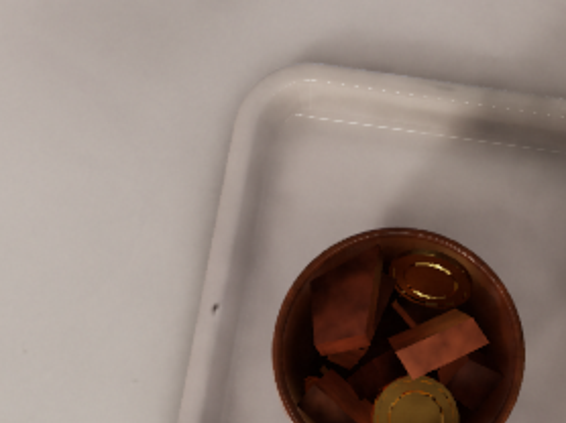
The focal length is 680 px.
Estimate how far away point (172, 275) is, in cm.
26.3
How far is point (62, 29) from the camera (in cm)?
27.7
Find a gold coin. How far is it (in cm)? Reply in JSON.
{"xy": [404, 415], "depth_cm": 18.9}
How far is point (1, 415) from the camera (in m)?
0.256
